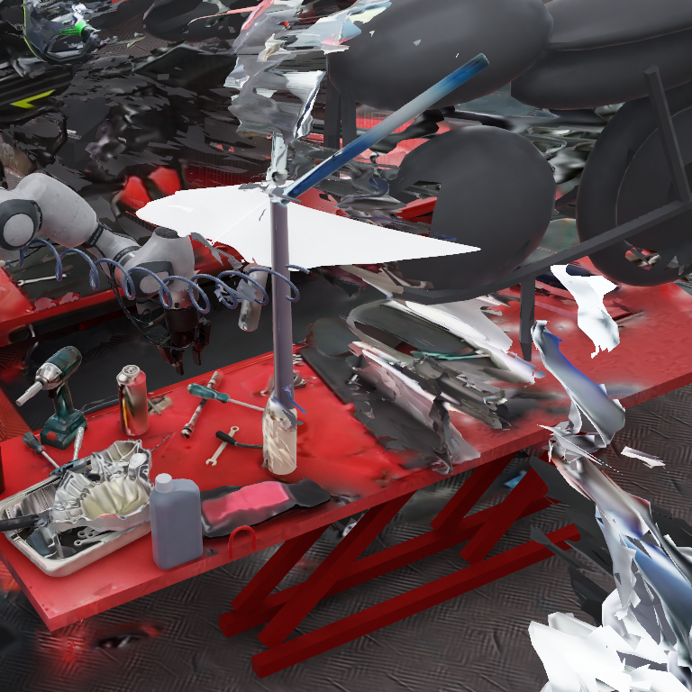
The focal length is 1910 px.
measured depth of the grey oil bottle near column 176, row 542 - 3.94 m
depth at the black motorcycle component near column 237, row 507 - 4.07 m
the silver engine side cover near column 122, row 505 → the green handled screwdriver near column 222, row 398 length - 0.46 m
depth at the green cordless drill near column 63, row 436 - 4.29 m
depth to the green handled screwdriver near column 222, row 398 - 4.42 m
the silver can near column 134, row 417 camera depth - 4.32 m
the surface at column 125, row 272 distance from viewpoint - 3.93 m
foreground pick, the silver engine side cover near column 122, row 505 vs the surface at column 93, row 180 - The silver engine side cover near column 122, row 505
